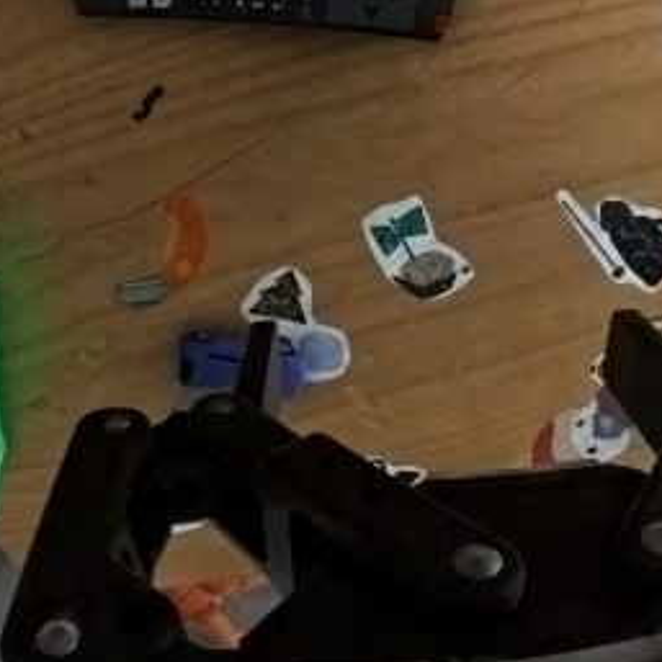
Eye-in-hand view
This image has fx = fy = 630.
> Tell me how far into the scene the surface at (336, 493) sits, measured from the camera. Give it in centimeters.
8.3 centimeters
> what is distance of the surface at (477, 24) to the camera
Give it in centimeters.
24.1 centimeters
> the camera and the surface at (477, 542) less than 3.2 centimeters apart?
No
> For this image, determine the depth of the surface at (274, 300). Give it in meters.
0.312 meters
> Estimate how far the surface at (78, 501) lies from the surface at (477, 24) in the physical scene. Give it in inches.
9.5 inches
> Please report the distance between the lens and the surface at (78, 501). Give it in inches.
3.5 inches
